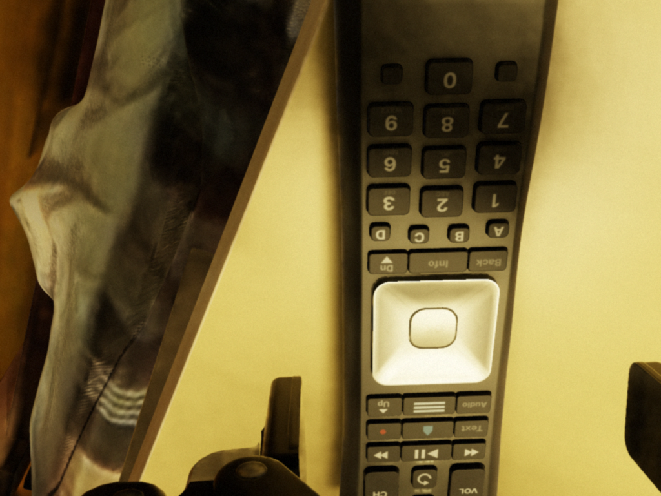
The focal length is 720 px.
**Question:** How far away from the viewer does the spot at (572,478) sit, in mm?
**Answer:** 257 mm.

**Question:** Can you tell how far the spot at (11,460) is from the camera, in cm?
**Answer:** 105 cm.

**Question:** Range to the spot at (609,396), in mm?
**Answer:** 239 mm.

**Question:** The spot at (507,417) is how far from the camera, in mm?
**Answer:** 242 mm.

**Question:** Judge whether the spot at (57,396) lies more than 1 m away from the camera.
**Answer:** Nope.

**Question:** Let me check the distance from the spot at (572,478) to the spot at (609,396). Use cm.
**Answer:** 4 cm.

